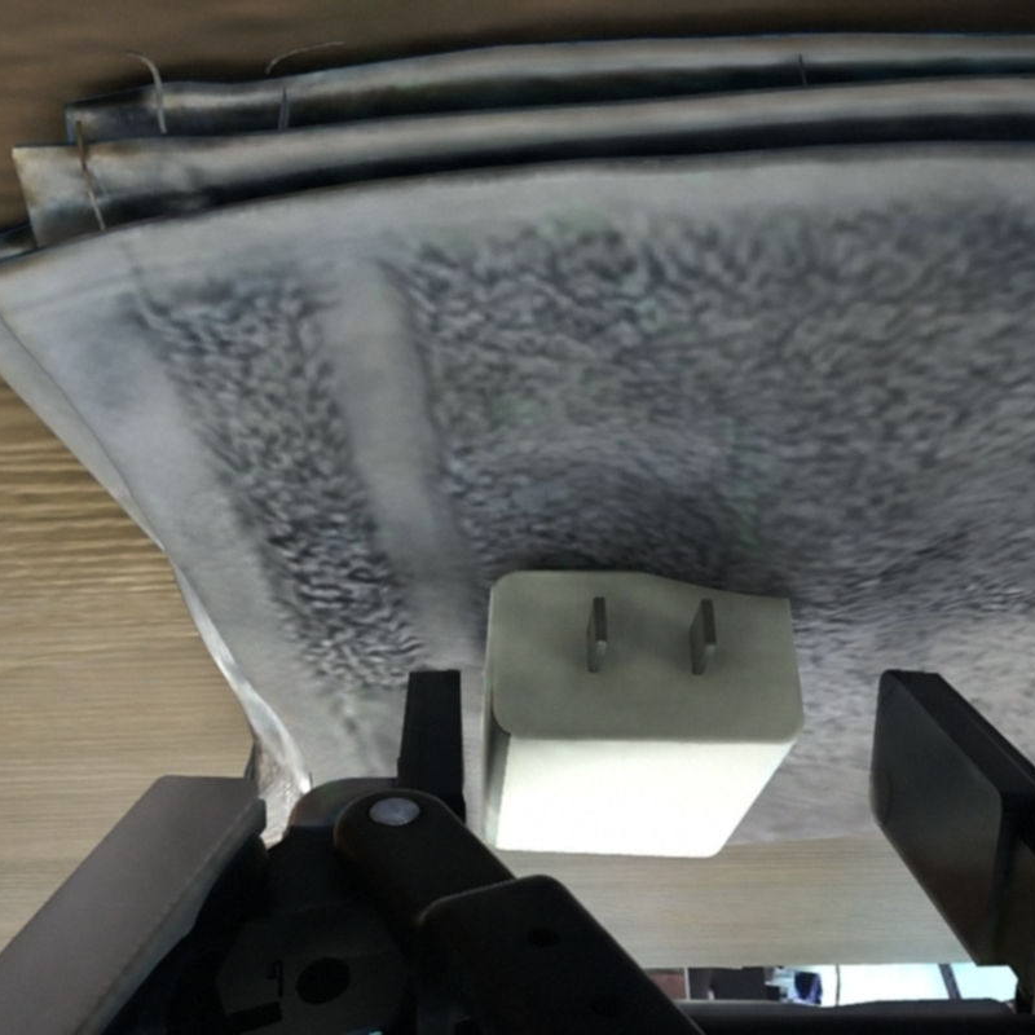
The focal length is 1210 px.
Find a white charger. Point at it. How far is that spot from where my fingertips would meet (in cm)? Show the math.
Where the fingertips would meet: at (659, 726), depth ≈ 17.2 cm
White charger: at (633, 681), depth ≈ 14.7 cm
Ahead = object depth - fingertip depth = 14.7 - 17.2 = -2.5 cm
Right of the fingertips ≈ -0.7 cm
Down from the fingertips ≈ -1.0 cm
Straight-line distance = √(ahead² + right² + down²) = √((-2.5)² + (-0.7)² + (-1.0)²) = 2.8 cm
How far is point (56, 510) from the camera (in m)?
0.184
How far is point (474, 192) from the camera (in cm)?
10.3
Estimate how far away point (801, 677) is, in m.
0.180
